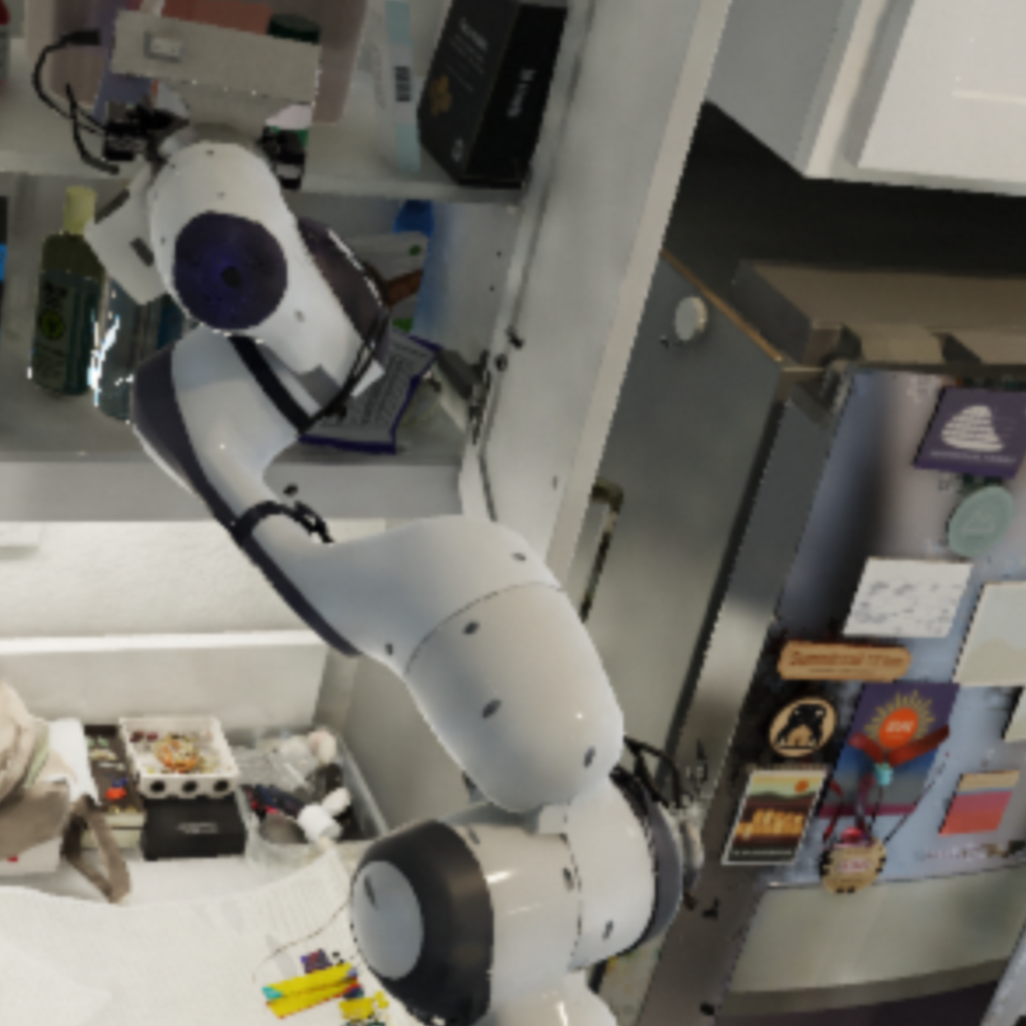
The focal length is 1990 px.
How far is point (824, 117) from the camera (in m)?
1.359
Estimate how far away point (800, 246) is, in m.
1.664
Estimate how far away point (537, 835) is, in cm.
115.6
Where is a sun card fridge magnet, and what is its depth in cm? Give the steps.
Pixel: (894, 768)
Opposite edges: (859, 846), (914, 679)
Apparent span = sqrt((914 - 859)^2 + (846 - 679)^2) = 176 px
Actual span: about 13.7 cm
Distance = focal length * actual span / apparent span = 1990 * 13.7 / 176 = 154.9 cm
